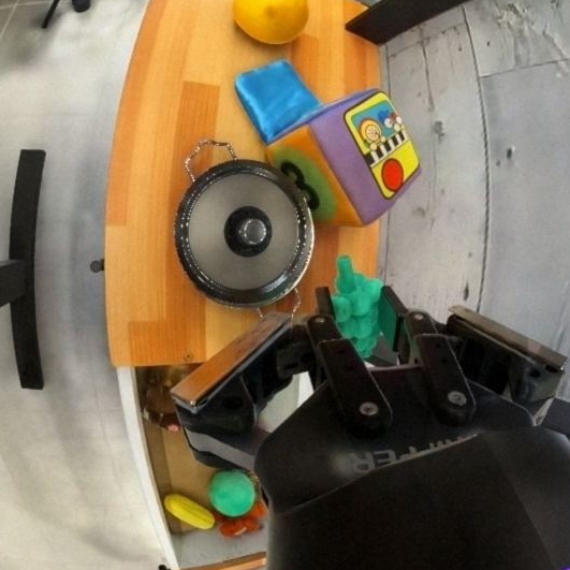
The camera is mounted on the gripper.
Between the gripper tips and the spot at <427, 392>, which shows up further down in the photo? The spot at <427, 392>
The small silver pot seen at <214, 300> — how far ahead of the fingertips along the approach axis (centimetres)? 2.2 cm
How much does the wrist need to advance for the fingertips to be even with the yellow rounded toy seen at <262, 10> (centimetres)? 6.9 cm
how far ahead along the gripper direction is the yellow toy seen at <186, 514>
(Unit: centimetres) 0.9 cm
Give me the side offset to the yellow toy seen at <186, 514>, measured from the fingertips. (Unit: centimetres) Left 17.2 cm
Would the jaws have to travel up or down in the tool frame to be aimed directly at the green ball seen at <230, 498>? Down
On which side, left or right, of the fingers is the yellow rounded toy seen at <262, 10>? Left
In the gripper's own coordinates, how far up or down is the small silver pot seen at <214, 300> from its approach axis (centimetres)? Down 1.1 cm
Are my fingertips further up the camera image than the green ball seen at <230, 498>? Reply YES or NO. YES
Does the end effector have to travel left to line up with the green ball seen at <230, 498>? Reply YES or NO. YES
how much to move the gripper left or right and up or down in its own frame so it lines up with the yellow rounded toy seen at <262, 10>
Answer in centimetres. Left 5.8 cm, up 20.0 cm
